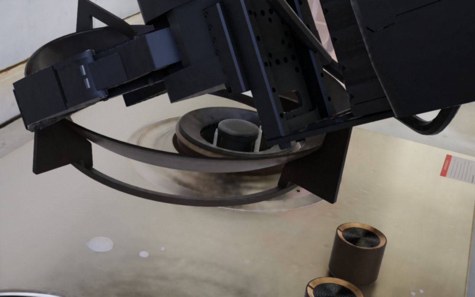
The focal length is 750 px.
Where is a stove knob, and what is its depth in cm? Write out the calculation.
Pixel: (363, 255)
Opposite edges: (332, 247), (382, 260)
Size in pixels = sqrt((382 - 332)^2 + (260 - 247)^2) = 52 px
Physical size: about 4.0 cm
Distance from the camera = focal length * physical size / size in pixels = 750 * 4.0 / 52 = 57.7 cm
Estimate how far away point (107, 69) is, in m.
0.383
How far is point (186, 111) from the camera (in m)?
0.881
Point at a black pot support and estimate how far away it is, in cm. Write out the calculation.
Pixel: (313, 175)
Opposite edges: (33, 156), (343, 169)
Size in pixels = sqrt((343 - 33)^2 + (169 - 156)^2) = 310 px
Physical size: about 19.9 cm
Distance from the camera = focal length * physical size / size in pixels = 750 * 19.9 / 310 = 48.1 cm
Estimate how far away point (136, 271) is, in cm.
57.1
